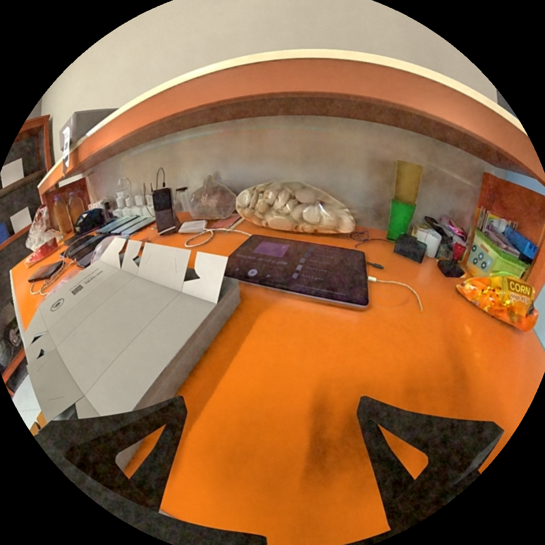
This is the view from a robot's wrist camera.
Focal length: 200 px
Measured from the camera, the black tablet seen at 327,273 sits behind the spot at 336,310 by 6 cm.
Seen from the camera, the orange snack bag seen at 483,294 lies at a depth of 22 cm.
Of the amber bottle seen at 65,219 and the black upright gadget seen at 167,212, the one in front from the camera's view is the black upright gadget.
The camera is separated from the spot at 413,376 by 16 cm.
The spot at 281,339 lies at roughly 22 cm from the camera.
